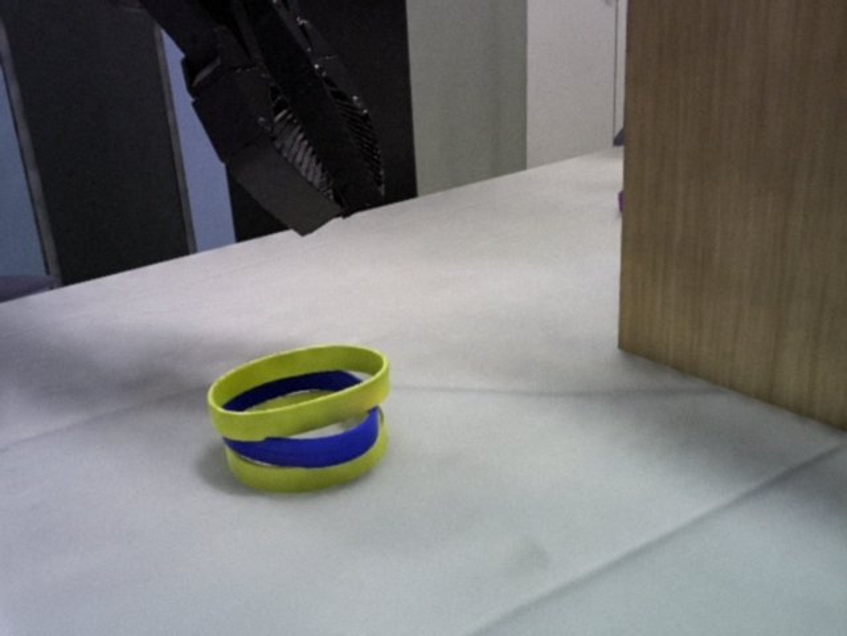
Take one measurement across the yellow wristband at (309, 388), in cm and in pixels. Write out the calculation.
Actual span ≈ 7.1 cm
Edges: (209, 411), (388, 371)
Apparent span = √((388 - 209)² + (411 - 371)²) = 183 px
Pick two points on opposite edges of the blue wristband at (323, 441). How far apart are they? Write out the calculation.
Actual span ≈ 5.0 cm
Edges: (247, 457), (378, 431)
Apparent span = √((378 - 247)² + (457 - 431)²) = 134 px
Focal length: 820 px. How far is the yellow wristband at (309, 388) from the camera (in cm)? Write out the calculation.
Depth = focal length · actual span / apparent span = 820 · 7.1 / 183 = 31.8 cm
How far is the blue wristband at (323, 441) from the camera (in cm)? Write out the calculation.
Depth = focal length · actual span / apparent span = 820 · 5.0 / 134 = 30.6 cm
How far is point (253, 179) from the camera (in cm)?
34.6
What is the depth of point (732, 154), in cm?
33.8
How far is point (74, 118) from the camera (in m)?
1.51
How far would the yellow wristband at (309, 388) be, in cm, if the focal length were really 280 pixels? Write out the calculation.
Depth = focal length · actual span / apparent span = 280 · 7.1 / 183 = 10.9 cm
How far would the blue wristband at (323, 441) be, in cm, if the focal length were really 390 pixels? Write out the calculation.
Depth = focal length · actual span / apparent span = 390 · 5.0 / 134 = 14.6 cm
